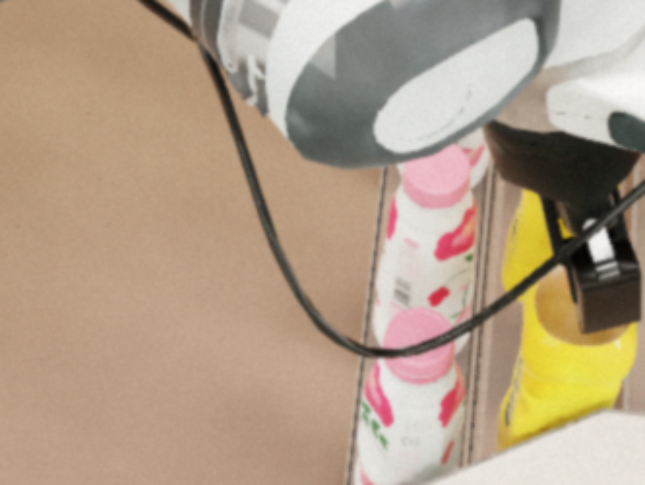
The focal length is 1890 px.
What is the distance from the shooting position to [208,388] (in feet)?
4.237

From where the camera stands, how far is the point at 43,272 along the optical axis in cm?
134.2

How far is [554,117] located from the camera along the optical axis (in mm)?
783

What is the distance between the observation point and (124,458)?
4.142ft

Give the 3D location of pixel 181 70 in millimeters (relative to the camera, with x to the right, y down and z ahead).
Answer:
(-107, -130, 1438)

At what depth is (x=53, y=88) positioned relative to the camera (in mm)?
1430

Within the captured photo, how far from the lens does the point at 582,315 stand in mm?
881

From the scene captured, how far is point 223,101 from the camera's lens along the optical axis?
76.7 cm

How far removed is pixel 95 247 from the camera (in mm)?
1353

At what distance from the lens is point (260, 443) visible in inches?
49.98

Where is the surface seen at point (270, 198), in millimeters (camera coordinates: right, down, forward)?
(-38, -32, 1376)

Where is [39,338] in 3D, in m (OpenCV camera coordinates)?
(-0.198, 0.067, 1.312)
